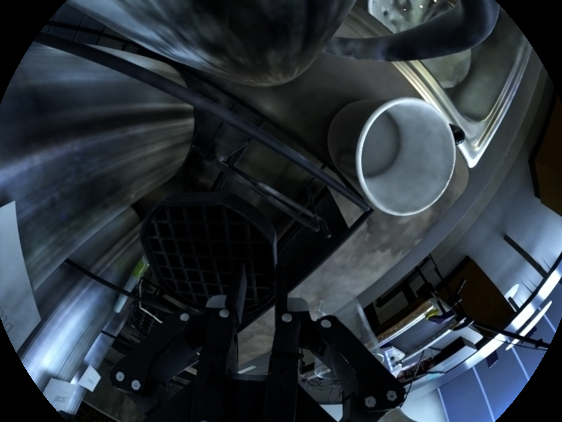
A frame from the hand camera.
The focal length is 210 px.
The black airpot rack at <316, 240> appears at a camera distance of 173 millimetres.
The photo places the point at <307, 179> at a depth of 223 millimetres.
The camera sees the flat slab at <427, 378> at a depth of 611 millimetres.
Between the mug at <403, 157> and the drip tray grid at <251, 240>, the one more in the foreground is the drip tray grid.
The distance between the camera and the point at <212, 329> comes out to 85 millimetres.
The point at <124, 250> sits 193 millimetres from the camera.
